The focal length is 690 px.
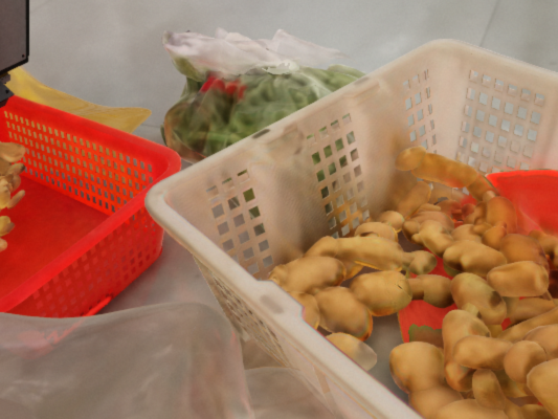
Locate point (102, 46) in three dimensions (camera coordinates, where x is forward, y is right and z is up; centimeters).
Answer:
(111.2, -28.5, 26.2)

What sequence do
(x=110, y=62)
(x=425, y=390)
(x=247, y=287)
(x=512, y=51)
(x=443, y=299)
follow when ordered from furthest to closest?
(x=110, y=62)
(x=512, y=51)
(x=443, y=299)
(x=425, y=390)
(x=247, y=287)

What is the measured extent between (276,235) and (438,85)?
0.226m

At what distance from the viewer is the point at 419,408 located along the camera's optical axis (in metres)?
0.517

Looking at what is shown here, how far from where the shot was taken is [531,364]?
47.0 cm

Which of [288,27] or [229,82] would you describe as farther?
[288,27]

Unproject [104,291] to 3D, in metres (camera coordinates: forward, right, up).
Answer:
(0.637, -0.161, -0.076)

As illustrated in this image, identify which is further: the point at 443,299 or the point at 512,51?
the point at 512,51

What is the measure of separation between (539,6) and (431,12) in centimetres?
16.8

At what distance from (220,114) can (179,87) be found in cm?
23.2

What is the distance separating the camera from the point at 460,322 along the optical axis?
53.3 centimetres

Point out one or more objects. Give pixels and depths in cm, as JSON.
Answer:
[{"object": "white plastic crate", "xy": [282, 186], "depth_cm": 58.9}, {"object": "ginger root", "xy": [533, 342], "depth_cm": 48.4}]

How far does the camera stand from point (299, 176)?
598mm

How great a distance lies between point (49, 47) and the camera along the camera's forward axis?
1.127 metres

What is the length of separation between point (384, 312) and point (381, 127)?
17.6cm

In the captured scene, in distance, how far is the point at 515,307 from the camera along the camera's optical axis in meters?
0.568

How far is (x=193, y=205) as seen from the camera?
0.537 metres

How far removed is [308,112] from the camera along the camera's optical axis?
0.583 meters
